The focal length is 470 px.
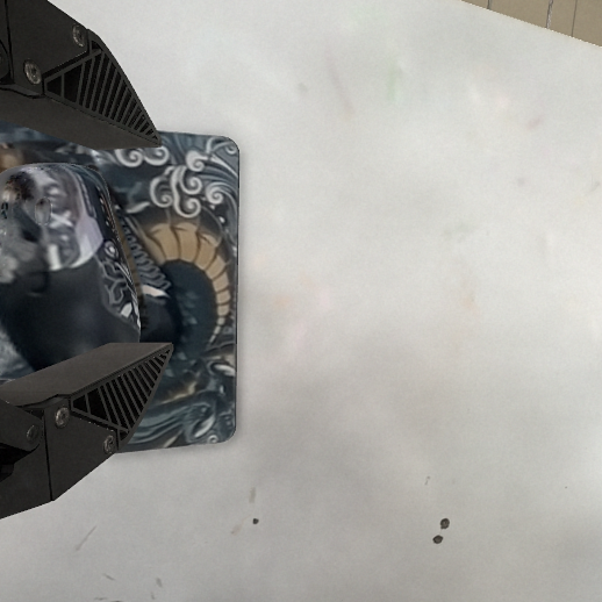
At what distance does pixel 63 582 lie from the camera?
28.7 cm

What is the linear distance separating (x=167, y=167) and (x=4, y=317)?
113 mm

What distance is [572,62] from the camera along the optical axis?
33.6 cm

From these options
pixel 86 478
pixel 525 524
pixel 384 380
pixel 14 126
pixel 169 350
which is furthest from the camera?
pixel 525 524

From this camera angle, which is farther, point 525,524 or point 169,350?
point 525,524

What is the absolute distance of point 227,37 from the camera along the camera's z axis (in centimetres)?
27.5

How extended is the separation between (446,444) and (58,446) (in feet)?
0.94

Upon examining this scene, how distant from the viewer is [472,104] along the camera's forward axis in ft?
1.05

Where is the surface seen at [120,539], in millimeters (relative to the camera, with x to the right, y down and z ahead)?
(-107, 143, 292)

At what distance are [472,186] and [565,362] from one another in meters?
0.16

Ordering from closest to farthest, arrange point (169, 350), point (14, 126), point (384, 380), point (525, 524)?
point (169, 350) < point (14, 126) < point (384, 380) < point (525, 524)

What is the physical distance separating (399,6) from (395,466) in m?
0.32

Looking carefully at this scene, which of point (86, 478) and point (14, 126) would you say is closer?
point (14, 126)

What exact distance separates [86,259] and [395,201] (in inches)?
7.54

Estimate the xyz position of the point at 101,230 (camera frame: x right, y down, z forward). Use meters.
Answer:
(-0.101, -0.036, 0.246)

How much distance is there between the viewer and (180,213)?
277 millimetres

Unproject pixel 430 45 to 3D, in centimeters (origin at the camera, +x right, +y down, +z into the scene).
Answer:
(8.8, -17.3, 30.7)

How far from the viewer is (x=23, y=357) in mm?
238

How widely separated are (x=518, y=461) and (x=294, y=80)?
1.073ft

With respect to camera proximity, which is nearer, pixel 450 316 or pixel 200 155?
pixel 200 155

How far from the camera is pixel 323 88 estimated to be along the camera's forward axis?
0.29m

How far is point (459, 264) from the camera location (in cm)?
33.0

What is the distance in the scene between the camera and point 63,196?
0.786 ft
